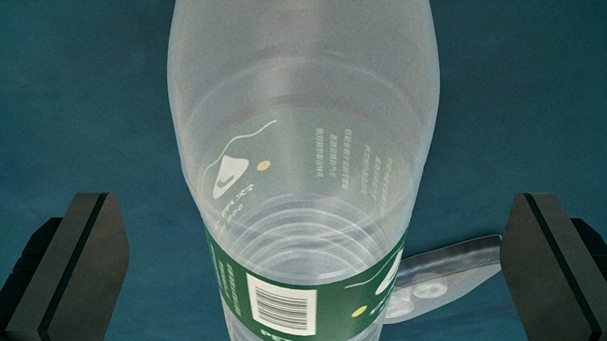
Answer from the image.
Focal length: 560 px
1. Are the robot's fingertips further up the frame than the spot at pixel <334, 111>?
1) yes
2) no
2)
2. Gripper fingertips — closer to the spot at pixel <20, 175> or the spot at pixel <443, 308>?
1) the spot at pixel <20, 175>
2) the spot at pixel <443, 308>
1)
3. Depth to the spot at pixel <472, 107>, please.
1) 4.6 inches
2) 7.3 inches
2)
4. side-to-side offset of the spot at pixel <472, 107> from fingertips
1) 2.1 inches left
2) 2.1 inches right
2)
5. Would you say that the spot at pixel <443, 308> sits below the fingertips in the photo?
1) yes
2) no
1)
